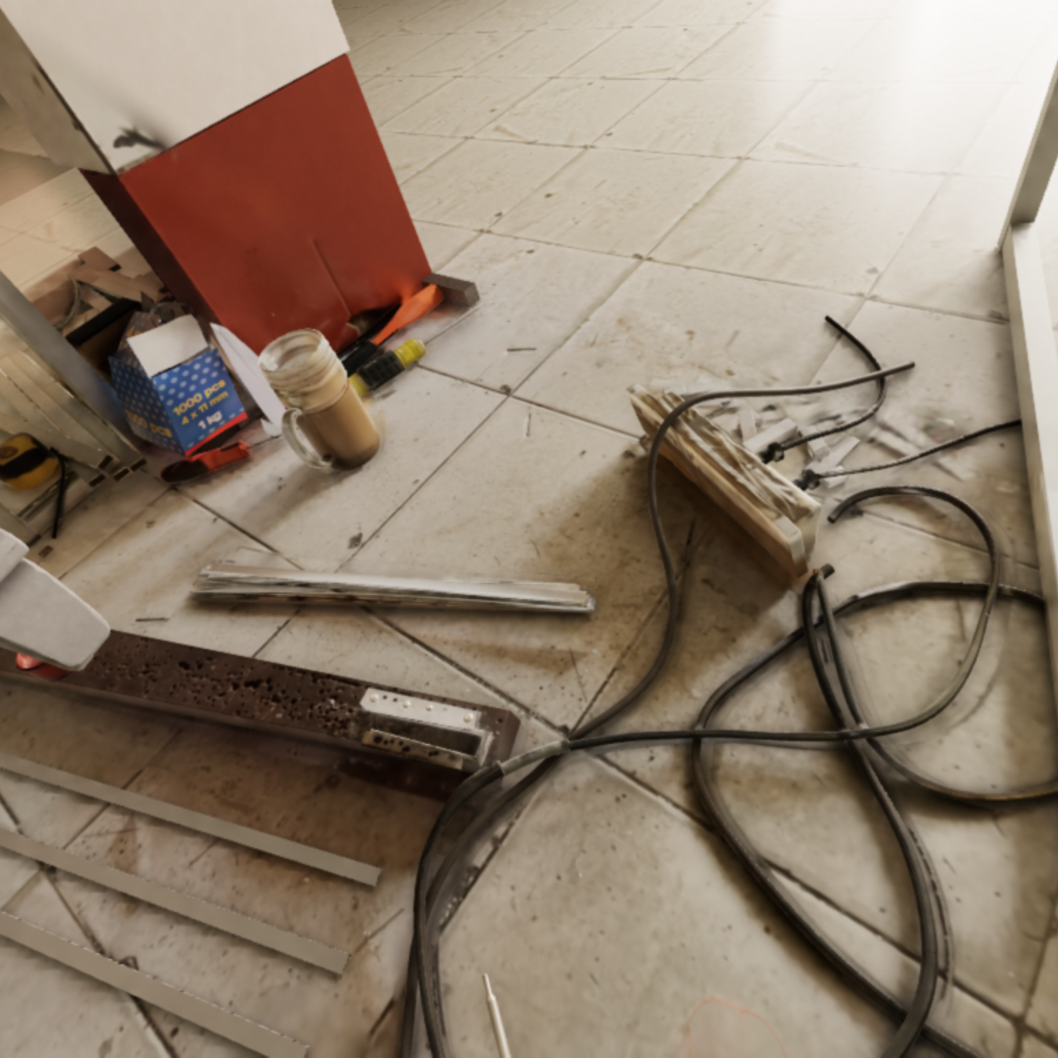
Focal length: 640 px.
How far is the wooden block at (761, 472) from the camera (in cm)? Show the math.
Physical span ≈ 7.3 cm
Edges: (726, 512), (782, 450)
Apparent span = √((782 − 726)² + (512 − 450)²) = 84 px
Distance = focal length × physical span ÷ apparent span = 640 × 7.3 ÷ 84 = 55.6 cm
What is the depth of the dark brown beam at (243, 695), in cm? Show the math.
Physical span ≈ 5.7 cm
Edges: (237, 725), (251, 657)
Apparent span = √((251 − 237)² + (725 − 657)²) = 69 px
Distance = focal length × physical span ÷ apparent span = 640 × 5.7 ÷ 69 = 52.9 cm
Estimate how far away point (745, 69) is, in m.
1.267
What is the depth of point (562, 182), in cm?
111.1
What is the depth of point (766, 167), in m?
1.001
